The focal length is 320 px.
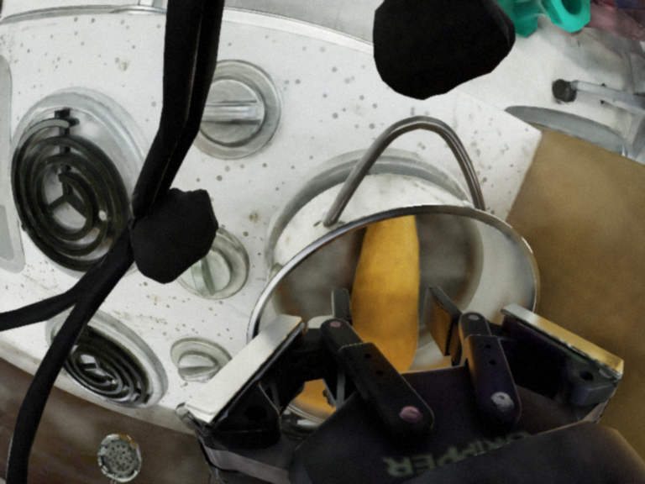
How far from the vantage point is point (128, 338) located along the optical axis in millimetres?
214

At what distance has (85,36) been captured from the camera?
0.121 m

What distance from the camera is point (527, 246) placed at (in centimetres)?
10.3

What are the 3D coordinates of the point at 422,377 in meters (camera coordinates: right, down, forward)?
(0.031, 0.042, 0.089)

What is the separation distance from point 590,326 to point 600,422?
4.4cm

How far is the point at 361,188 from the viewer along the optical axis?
0.414 ft

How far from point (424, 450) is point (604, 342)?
0.104m

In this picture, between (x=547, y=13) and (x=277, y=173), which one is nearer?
(x=277, y=173)

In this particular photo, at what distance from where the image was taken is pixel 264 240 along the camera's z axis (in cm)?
18.7

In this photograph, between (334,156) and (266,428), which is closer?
(266,428)

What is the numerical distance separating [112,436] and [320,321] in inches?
9.67

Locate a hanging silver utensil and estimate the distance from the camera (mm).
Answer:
(123,479), 181 mm

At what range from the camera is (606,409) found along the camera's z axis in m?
0.082

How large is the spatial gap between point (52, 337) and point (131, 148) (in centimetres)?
21.8

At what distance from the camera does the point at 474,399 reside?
2.93 inches

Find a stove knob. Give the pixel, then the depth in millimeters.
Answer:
(207,369), 220 millimeters

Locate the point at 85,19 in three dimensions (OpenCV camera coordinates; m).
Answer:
(-0.138, -0.129, 0.116)

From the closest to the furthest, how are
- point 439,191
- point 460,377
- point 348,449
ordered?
point 348,449 < point 460,377 < point 439,191

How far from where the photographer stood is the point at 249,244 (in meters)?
0.188
